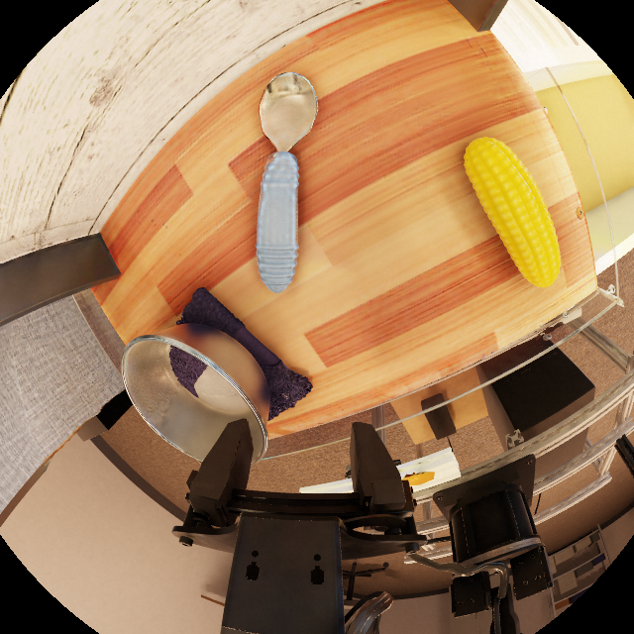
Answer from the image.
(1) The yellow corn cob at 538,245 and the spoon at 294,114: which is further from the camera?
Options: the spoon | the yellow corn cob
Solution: the spoon
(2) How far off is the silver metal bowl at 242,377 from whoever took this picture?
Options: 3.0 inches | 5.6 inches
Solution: 5.6 inches
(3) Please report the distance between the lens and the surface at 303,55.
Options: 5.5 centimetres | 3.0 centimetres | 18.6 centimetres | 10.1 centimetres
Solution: 10.1 centimetres
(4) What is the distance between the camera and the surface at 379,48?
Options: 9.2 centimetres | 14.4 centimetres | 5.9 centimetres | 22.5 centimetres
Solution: 9.2 centimetres
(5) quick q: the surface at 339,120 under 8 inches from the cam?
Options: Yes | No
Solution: Yes
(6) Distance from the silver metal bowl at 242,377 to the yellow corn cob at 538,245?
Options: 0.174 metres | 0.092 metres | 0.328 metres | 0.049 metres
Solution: 0.174 metres
